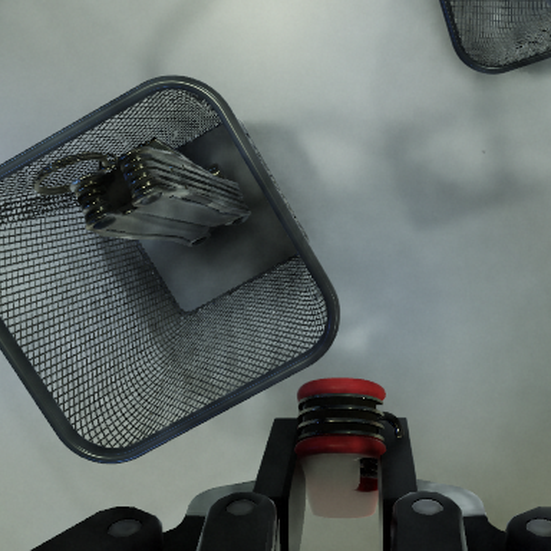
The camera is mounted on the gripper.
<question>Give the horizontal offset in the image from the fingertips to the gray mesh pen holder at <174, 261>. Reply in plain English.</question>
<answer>Something like 8.0 centimetres to the left.</answer>
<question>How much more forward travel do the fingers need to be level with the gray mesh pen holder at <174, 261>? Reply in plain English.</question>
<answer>Roughly 16.2 centimetres.</answer>
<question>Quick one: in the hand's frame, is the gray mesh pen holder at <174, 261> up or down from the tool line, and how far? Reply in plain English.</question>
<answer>You need 1.4 centimetres up.</answer>
